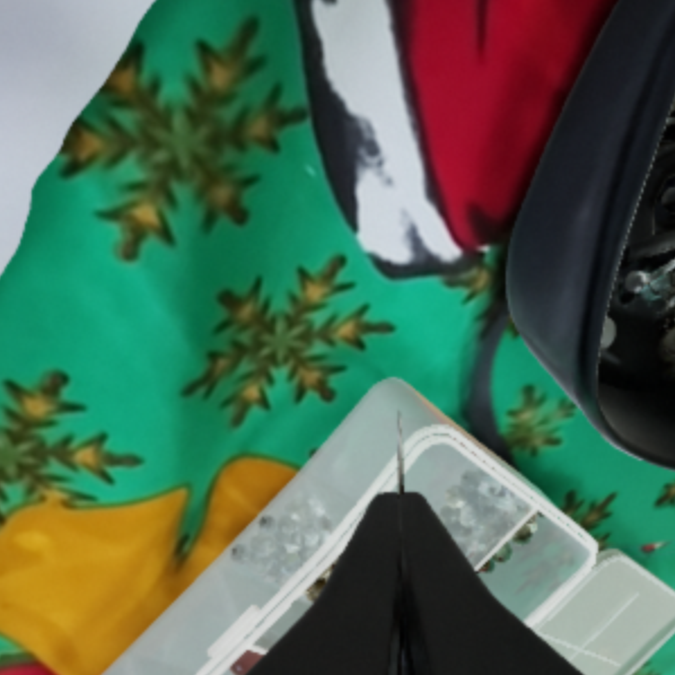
camera to the spot at x=37, y=590 distance pls
Use centimetres. A rough figure will do.

roughly 20 centimetres

Which of the two, the spot at x=34, y=143 or the spot at x=673, y=640, is further from the camera?

the spot at x=673, y=640

Please give distance of the spot at x=193, y=400 from the spot at x=34, y=143. Use centimetres. A rough figure will do.

roughly 6 centimetres

